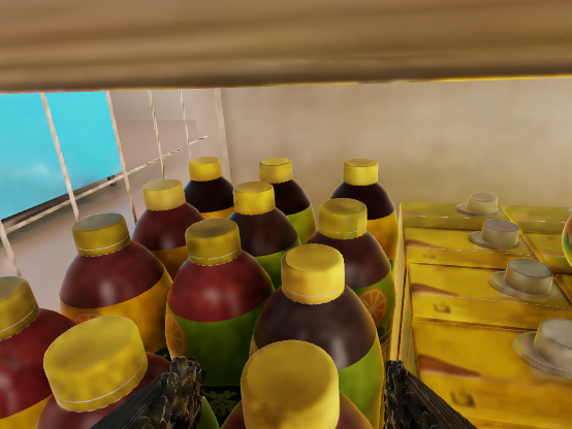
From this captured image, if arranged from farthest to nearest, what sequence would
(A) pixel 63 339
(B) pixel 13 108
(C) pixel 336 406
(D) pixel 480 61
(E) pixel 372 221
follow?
(B) pixel 13 108 → (E) pixel 372 221 → (A) pixel 63 339 → (C) pixel 336 406 → (D) pixel 480 61

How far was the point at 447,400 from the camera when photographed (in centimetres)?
16.1

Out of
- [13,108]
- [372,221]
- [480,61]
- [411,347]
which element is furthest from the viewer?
[13,108]

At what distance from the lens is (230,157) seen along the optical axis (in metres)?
0.47

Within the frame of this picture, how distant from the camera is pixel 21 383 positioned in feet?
0.53

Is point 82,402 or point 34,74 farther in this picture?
point 82,402

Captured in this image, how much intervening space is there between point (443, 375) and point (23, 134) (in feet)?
4.34

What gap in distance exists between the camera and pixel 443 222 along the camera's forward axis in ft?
1.07

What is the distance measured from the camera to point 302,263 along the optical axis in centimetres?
17.5

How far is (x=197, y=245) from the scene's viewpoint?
0.21 metres

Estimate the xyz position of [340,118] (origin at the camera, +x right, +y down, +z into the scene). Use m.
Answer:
(0.062, -0.109, 0.420)

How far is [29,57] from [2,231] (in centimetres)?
22.4

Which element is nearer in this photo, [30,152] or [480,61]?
[480,61]

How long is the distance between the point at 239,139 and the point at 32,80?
1.422 ft

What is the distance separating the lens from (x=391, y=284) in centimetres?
24.3

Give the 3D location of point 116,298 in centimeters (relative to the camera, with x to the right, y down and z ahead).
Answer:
(-10.1, 5.0, 22.6)

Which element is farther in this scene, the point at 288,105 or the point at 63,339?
the point at 288,105

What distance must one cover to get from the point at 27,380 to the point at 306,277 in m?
0.13

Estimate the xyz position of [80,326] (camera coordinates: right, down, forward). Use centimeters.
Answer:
(-7.7, 4.2, 14.2)

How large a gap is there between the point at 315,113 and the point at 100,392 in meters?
0.36

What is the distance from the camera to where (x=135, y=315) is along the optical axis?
0.759 ft

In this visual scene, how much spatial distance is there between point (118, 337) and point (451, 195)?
387 millimetres

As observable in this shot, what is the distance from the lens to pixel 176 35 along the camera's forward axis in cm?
3.1
